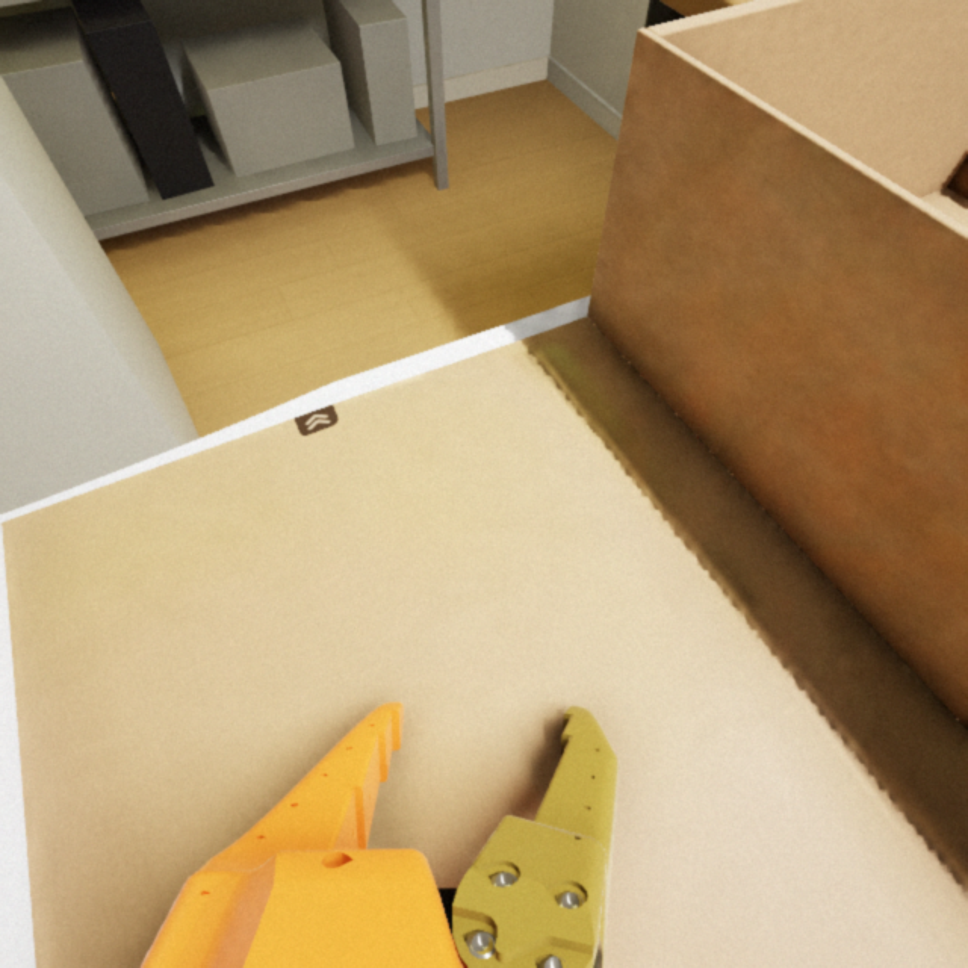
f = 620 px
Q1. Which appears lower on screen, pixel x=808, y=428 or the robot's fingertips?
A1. The robot's fingertips

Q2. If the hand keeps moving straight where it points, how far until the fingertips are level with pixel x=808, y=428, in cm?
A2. 2.5 cm

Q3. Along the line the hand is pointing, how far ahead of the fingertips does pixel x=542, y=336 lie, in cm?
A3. 11.1 cm

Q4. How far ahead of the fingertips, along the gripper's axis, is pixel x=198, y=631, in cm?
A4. 1.8 cm

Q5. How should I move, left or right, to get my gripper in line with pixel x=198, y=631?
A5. Left

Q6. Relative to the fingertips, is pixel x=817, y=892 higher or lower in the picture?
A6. Lower

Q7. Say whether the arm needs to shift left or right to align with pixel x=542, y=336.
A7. Right

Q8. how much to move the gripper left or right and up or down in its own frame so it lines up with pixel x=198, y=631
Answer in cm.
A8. 7.6 cm left; 1.4 cm up

